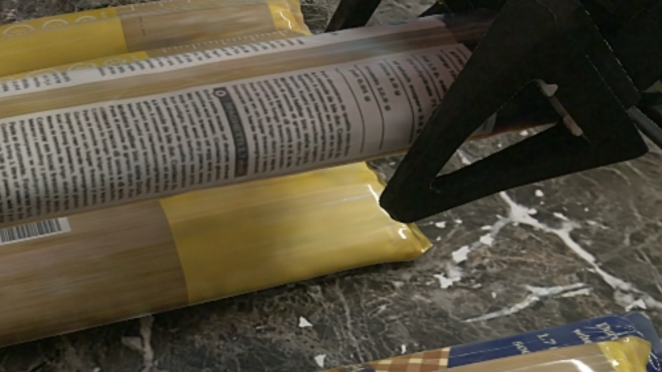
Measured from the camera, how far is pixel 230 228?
589 mm

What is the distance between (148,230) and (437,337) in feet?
0.49

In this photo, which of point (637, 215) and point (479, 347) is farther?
point (637, 215)

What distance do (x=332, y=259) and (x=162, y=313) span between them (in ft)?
0.29

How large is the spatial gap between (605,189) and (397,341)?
182 millimetres

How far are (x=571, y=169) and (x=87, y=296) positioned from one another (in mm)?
276

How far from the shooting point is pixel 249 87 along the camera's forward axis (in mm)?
350

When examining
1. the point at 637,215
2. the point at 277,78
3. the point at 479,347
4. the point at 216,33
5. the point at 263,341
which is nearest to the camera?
the point at 277,78

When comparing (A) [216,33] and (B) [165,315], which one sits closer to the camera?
(B) [165,315]

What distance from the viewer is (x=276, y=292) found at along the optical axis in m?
0.59

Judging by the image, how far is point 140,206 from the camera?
0.60 m

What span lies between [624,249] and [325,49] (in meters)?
0.31

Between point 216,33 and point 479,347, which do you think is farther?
point 216,33

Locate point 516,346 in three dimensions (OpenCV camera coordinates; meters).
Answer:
(0.080, 0.069, 0.514)

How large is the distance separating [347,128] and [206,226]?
252 millimetres

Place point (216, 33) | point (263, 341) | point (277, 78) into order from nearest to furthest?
point (277, 78), point (263, 341), point (216, 33)

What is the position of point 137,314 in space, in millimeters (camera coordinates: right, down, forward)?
(-94, 62, 568)

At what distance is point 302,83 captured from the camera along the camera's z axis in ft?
1.16

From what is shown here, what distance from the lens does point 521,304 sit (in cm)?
58.9

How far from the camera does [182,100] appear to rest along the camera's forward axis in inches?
13.44

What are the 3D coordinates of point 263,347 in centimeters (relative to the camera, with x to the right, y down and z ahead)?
(-3.2, 7.7, 55.9)

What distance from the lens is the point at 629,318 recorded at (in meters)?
0.54

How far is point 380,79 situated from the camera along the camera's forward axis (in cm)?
35.8
